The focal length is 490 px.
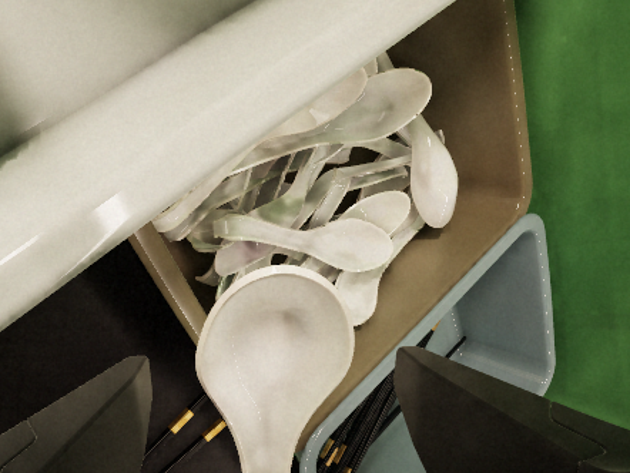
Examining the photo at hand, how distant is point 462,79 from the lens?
1.340ft

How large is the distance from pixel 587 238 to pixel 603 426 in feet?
1.422

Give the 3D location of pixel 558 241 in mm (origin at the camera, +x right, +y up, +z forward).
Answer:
(210, -9, 482)

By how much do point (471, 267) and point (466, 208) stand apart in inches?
2.66

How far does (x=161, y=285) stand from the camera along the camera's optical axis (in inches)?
8.95

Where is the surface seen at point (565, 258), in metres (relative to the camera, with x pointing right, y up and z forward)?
(0.220, -0.025, 0.487)

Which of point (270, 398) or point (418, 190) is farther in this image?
point (418, 190)

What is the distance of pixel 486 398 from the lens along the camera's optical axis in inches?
3.12

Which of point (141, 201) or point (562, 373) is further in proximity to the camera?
point (562, 373)

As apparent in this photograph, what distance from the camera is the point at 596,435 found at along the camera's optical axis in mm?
67

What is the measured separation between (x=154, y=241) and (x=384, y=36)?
130 millimetres

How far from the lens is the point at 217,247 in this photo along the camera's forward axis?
12.00 inches

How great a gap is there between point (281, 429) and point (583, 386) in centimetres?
52.2

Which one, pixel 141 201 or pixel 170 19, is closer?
pixel 141 201

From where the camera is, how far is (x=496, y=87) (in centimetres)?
40.1

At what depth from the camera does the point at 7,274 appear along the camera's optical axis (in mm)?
134

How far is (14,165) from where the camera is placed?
8.45 inches
